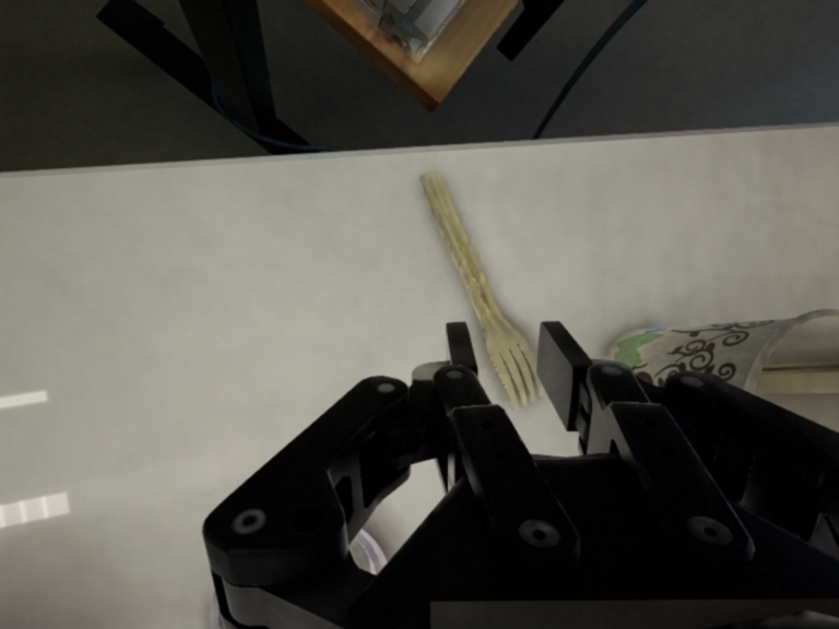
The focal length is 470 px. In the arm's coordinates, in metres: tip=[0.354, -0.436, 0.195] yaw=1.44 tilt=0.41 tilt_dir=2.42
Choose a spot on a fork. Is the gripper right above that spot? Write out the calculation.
Fork: at (503, 337)
Spot straight below the gripper: (427, 330)
Error right in the image: about 0.042 m
Error up in the image: about -0.006 m
Image right, in the arm's axes = (cos(yaw), sin(yaw)) = (cos(1.44), sin(1.44)) = (0.130, 0.991)
Image up, in the arm's axes = (-sin(yaw), cos(yaw)) = (-0.991, 0.130)
Move = error right * image right + error up * image up = 0.042 * (0.130, 0.991) + (-0.006) * (-0.991, 0.130) = (0.011, 0.041) m
New position = tip + move = (0.354, -0.436) + (0.011, 0.041) = (0.365, -0.395) m
Length of the move = sqrt(0.011^2 + 0.041^2) = 0.042 m
Lined up (within 0.02 m)? 0.042 >= 0.02, so no
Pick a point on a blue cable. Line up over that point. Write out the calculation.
Blue cable: at (593, 51)
Spot straight below the gripper: (427, 330)
Error right in the image: about 0.217 m
Error up in the image: about 0.261 m
Image right, in the arm's axes = (cos(yaw), sin(yaw)) = (cos(1.44), sin(1.44)) = (0.130, 0.991)
Image up, in the arm's axes = (-sin(yaw), cos(yaw)) = (-0.991, 0.130)
Move = error right * image right + error up * image up = 0.217 * (0.130, 0.991) + 0.261 * (-0.991, 0.130) = (-0.230, 0.249) m
New position = tip + move = (0.354, -0.436) + (-0.230, 0.249) = (0.124, -0.187) m
Length of the move = sqrt((-0.230)^2 + 0.249^2) = 0.339 m
Lined up before moving (within 0.02 m)? 0.339 >= 0.02, so no
